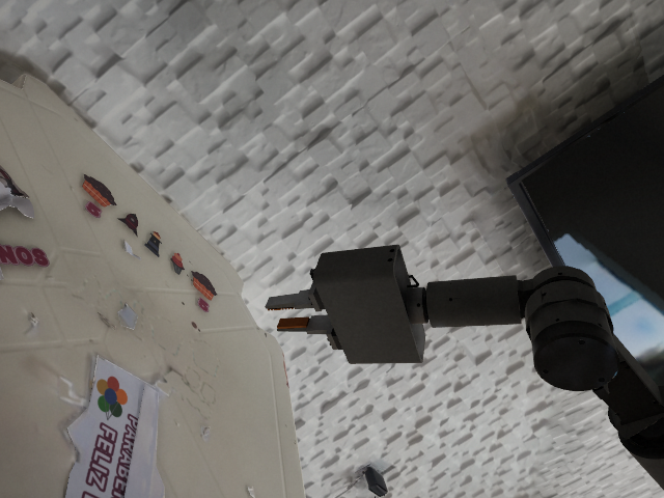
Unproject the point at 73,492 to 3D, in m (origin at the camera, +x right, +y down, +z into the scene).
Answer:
(-0.172, 0.161, 0.319)

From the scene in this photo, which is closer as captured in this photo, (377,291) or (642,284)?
(377,291)

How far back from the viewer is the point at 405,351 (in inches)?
20.61

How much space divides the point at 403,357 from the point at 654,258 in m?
0.62

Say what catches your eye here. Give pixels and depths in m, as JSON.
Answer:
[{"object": "maroon name cutout", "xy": [25, 257], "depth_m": 0.409}, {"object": "printed sheet", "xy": [94, 468], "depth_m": 0.345}, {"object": "cupcake cutout", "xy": [89, 183], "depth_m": 0.576}]

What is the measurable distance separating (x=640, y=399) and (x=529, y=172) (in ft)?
1.31

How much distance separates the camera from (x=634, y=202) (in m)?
0.82

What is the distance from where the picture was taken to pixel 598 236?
84.2cm

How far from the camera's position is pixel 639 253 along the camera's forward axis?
0.88 m

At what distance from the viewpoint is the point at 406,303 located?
495mm

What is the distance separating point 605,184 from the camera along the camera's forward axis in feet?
2.59

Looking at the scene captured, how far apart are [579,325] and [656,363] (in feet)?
2.81

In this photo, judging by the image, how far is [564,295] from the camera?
1.355 ft

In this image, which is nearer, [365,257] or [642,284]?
[365,257]

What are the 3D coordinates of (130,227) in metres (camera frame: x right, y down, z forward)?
(-0.249, -0.026, 0.595)

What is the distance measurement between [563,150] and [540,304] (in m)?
0.41

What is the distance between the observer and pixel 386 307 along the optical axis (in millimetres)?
489
